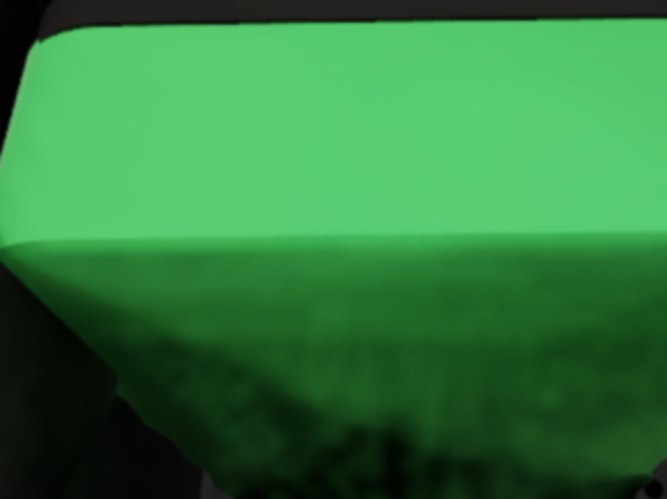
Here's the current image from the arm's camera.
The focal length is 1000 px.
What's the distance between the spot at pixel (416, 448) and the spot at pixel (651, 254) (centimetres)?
about 5.4cm

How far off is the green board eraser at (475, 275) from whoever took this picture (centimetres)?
about 6.4cm

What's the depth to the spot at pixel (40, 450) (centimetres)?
about 7.2cm

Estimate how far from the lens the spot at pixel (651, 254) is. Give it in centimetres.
about 6.0cm

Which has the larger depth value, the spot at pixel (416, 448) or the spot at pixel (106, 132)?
the spot at pixel (416, 448)

